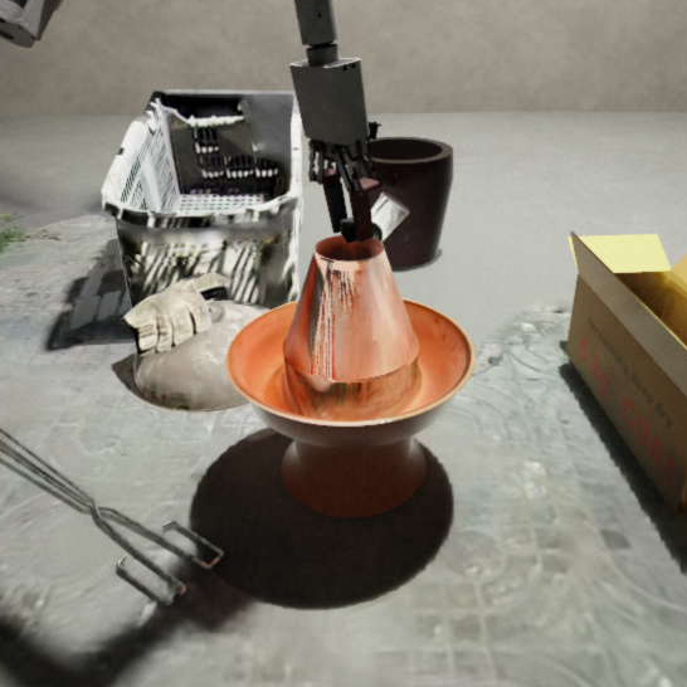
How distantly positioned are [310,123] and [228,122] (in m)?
0.93

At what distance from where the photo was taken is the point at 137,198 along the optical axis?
1.32 metres

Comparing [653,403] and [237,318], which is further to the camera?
[237,318]

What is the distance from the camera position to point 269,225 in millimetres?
1205

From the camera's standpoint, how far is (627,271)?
1120mm

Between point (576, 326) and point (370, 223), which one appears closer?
point (370, 223)

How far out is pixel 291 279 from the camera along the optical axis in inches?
51.36

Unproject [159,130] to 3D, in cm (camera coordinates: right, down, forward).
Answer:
(-42.5, -49.4, 149.1)

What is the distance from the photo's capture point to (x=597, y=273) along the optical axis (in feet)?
3.29

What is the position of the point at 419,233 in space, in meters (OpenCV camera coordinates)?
(0.177, -0.257, 1.495)

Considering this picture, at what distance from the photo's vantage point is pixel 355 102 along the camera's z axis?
0.67 meters

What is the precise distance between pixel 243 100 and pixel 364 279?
0.95m

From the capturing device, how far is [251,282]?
130.0 cm

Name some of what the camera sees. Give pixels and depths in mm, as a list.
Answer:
- orange hot pot [359,351]: 776 mm
- open cardboard box [623,335]: 961 mm
- beige work glove [154,332]: 1121 mm

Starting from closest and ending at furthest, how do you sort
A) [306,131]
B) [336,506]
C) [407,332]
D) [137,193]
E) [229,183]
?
[306,131] → [407,332] → [336,506] → [137,193] → [229,183]

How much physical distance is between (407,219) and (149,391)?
691mm

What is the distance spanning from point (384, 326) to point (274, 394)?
18.7 centimetres

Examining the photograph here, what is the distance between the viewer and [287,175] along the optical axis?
1.66 m
